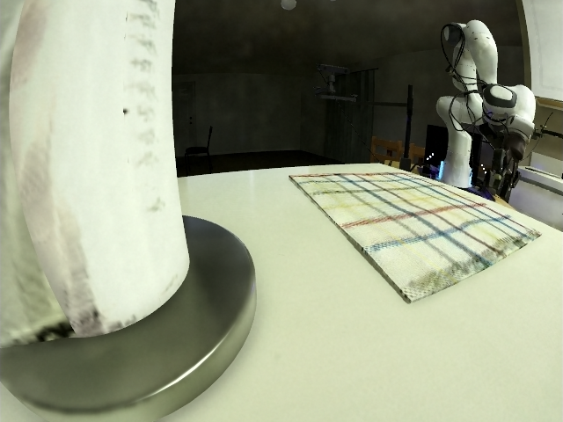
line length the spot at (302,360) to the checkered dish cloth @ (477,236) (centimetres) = 19.9
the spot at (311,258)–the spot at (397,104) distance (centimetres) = 128.0
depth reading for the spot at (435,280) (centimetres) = 12.8
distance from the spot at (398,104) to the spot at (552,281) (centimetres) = 125.4
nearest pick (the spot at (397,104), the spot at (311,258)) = spot at (311,258)
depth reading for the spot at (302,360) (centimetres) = 8.7
